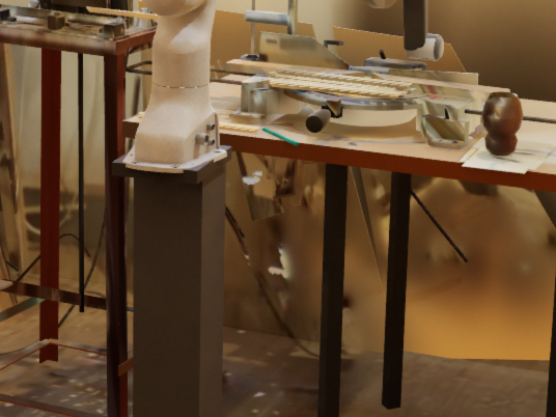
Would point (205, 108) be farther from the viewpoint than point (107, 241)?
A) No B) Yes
A

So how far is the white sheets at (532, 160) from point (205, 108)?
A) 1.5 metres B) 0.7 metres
B

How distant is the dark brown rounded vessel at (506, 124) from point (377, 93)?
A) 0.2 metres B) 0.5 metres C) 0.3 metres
C

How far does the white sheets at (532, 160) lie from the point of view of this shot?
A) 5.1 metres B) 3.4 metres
B

